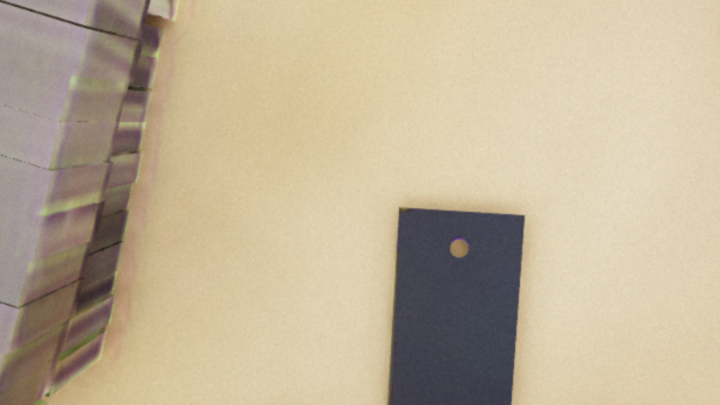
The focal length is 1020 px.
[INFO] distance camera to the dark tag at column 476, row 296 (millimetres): 254
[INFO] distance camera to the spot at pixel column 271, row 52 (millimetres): 256
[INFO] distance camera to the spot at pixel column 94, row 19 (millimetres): 190
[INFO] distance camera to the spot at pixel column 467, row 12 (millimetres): 251
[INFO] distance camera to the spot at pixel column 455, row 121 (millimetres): 254
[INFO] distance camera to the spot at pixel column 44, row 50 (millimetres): 187
